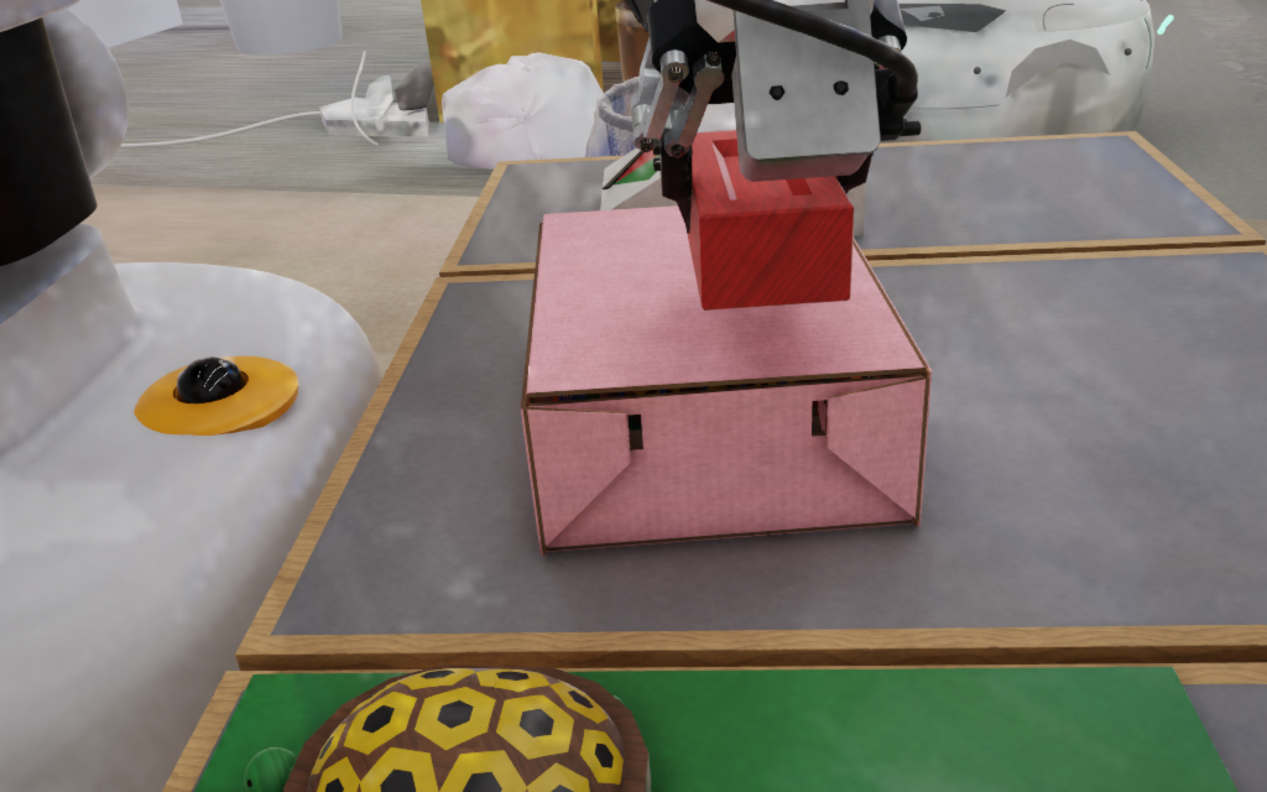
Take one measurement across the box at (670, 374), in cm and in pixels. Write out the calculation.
Real span ≈ 18.3 cm
Endpoints: (522, 386), (922, 355)
Apparent span = √((922 − 522)² + (386 − 355)²) = 401 px
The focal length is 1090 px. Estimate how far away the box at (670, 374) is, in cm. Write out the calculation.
Depth = focal length × real span ÷ apparent span = 1090 × 18.3 ÷ 401 = 49.7 cm
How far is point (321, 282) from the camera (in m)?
1.48
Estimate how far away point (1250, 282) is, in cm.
73.9
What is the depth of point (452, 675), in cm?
39.4
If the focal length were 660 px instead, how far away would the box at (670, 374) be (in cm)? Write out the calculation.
Depth = focal length × real span ÷ apparent span = 660 × 18.3 ÷ 401 = 30.1 cm
